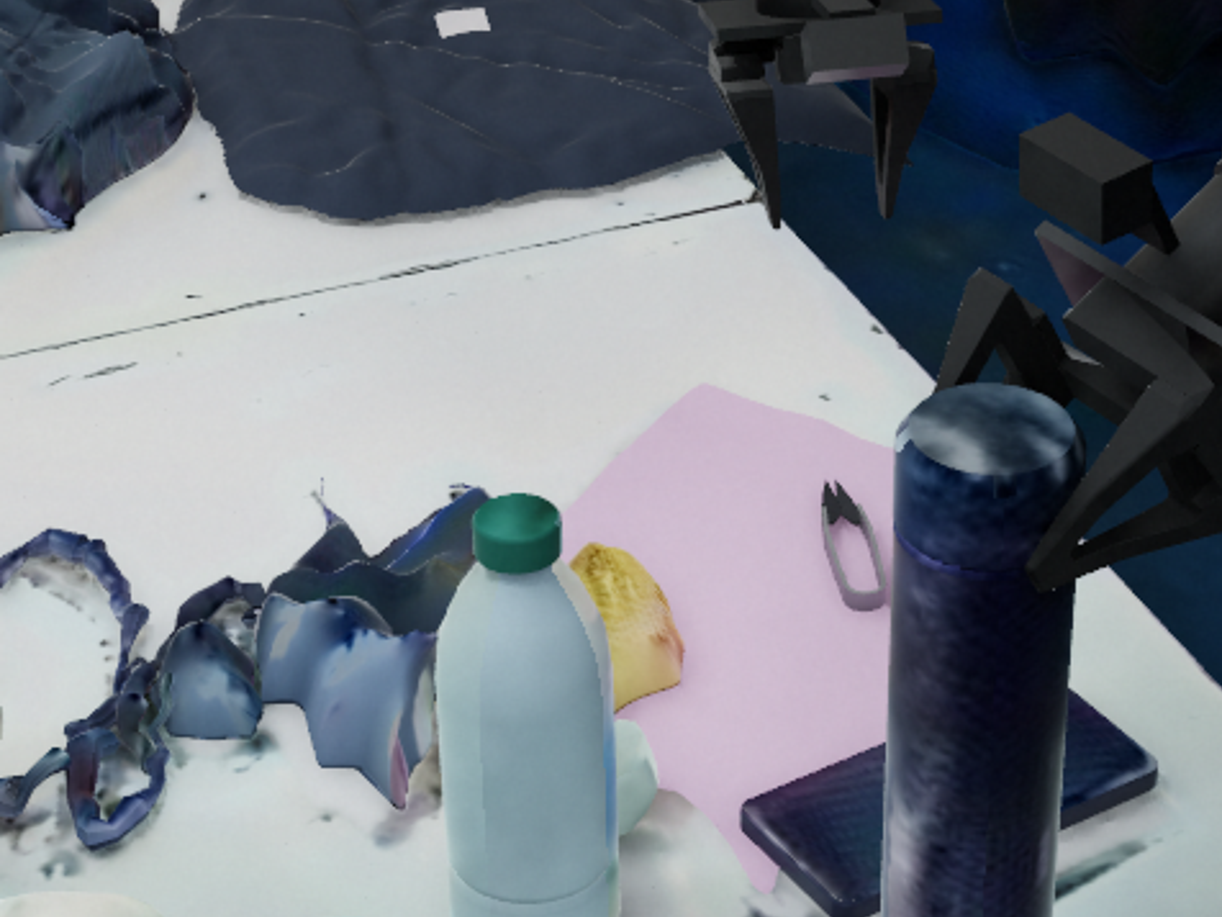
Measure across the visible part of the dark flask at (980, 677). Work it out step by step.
True size ≈ 6.4 cm
Opposite edges: (888, 675), (1067, 680)
Size in the image = √((1067 − 888)² + (680 − 675)²) = 179 px
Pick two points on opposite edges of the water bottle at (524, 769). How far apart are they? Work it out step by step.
True size ≈ 6.8 cm
Opposite edges: (441, 775), (616, 764)
Size in the image = √((616 − 441)² + (775 − 764)²) = 175 px
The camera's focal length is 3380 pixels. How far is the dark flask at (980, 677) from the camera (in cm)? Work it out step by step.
Distance from the camera = focal length × true size ÷ size in the image = 3380 × 6.4 ÷ 179 = 120.8 cm
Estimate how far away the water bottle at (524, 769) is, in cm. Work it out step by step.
Distance from the camera = focal length × true size ÷ size in the image = 3380 × 6.8 ÷ 175 = 131.3 cm
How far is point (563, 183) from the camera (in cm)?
191.8
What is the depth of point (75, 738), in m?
1.451
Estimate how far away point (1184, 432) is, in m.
1.131
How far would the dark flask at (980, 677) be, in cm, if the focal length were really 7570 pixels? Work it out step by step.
Distance from the camera = focal length × true size ÷ size in the image = 7570 × 6.4 ÷ 179 = 270.7 cm
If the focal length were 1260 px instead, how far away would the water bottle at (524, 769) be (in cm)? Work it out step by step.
Distance from the camera = focal length × true size ÷ size in the image = 1260 × 6.8 ÷ 175 = 49.0 cm
